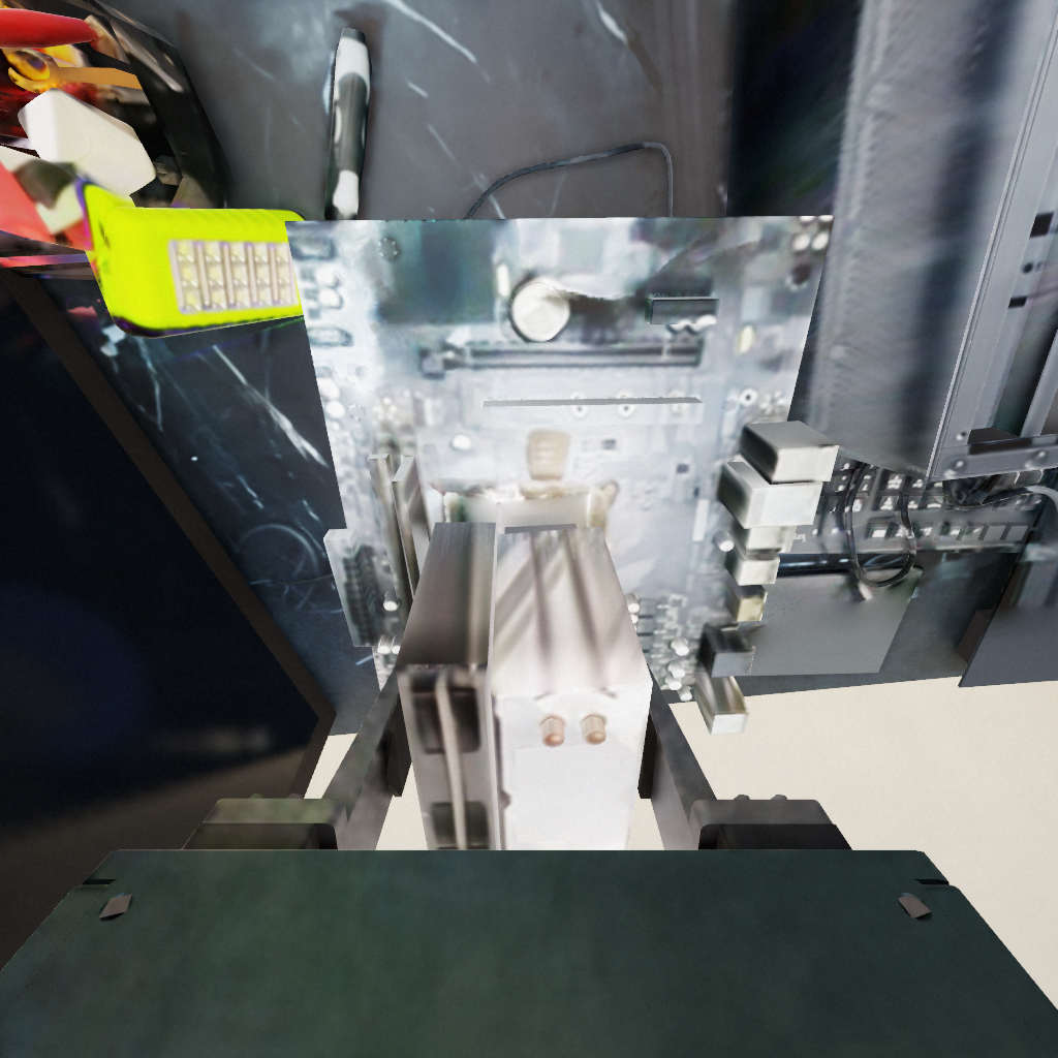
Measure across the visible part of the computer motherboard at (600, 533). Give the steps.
True size: about 21.0 cm
Edges: (324, 536), (795, 532)
Size in pixels = sqrt((795 - 324)^2 + (536 - 532)^2) = 471 px
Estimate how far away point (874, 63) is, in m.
0.20
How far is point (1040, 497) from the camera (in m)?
0.43
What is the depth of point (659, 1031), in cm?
6.7
